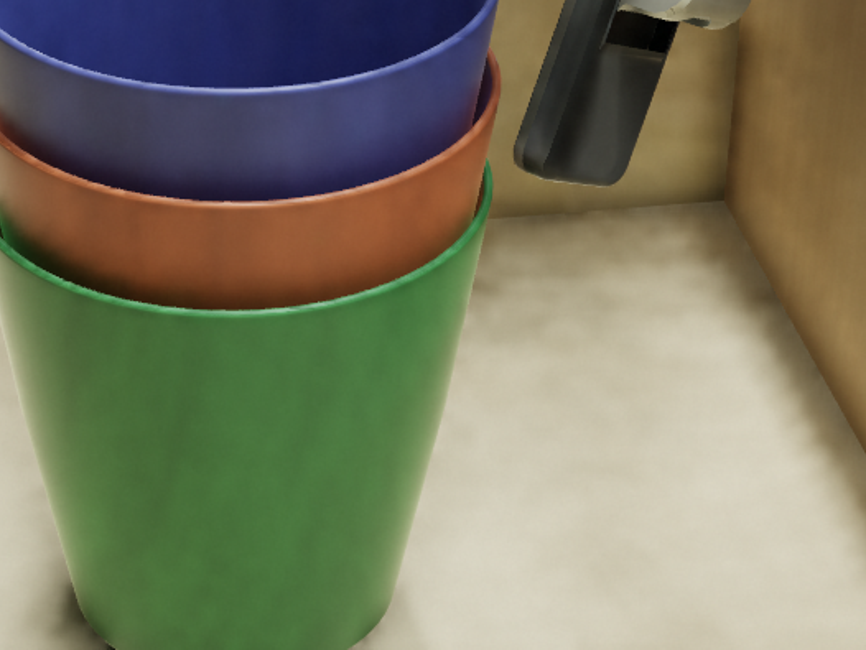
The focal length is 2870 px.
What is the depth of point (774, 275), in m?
0.554
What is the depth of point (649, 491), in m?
0.497
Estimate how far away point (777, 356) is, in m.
0.535
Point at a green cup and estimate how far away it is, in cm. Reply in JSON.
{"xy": [153, 446], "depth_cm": 41.5}
